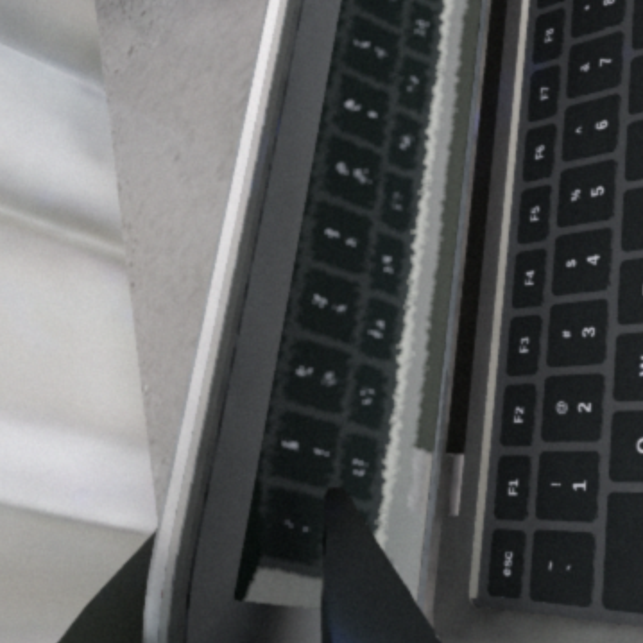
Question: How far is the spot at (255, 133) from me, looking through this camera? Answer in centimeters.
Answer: 7.0

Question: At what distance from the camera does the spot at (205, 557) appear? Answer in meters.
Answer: 0.066

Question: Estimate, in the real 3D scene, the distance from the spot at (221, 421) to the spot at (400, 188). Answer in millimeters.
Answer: 77

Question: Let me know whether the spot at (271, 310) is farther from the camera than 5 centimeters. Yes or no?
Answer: yes

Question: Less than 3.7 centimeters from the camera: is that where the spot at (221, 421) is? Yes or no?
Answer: no

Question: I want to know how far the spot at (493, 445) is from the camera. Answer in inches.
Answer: 10.2

